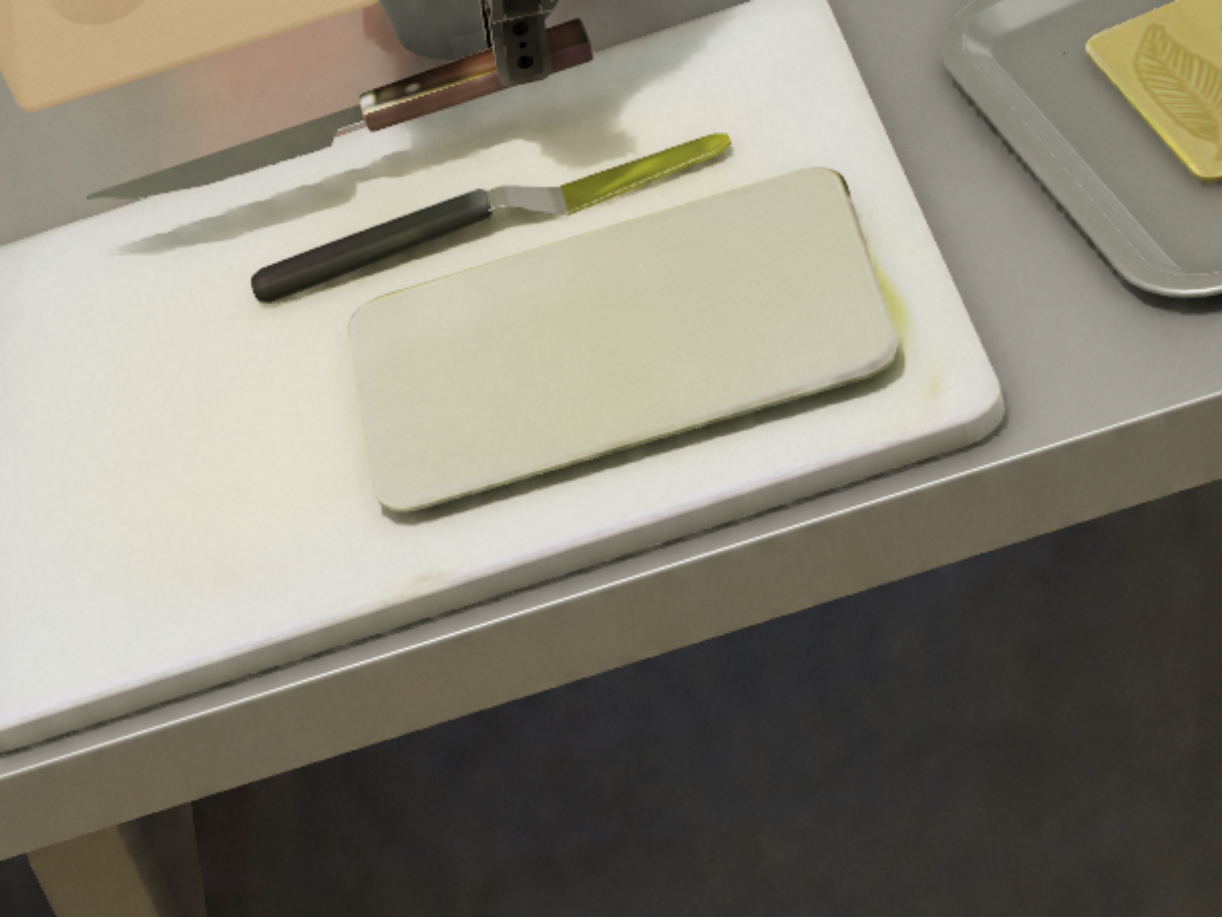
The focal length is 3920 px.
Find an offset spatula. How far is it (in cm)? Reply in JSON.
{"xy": [302, 274], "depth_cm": 158.1}
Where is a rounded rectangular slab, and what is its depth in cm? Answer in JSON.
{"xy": [690, 272], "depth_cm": 150.3}
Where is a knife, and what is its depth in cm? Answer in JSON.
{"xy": [481, 81], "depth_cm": 160.1}
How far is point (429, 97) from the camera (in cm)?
160.2
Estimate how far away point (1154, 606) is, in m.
1.84
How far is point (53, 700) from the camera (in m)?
1.45
